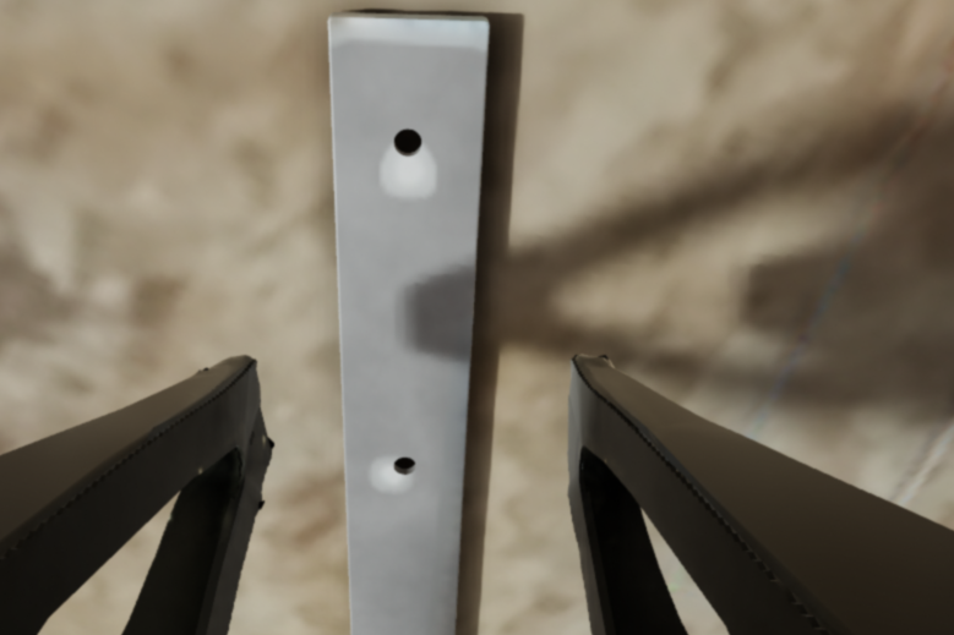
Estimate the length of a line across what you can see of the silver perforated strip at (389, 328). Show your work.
Real span ≈ 2.2 cm
Endpoints: (339, 328), (472, 328)
Apparent span = 472 - 339 = 133 px
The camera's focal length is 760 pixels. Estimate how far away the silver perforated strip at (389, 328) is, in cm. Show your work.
Depth = focal length * real span / apparent span = 760 * 2.2 / 133 = 12.6 cm
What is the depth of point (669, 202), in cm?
12.4
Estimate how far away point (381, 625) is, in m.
0.163
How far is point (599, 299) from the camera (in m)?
0.133
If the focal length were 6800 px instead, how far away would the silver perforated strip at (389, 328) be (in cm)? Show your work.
Depth = focal length * real span / apparent span = 6800 * 2.2 / 133 = 112.5 cm
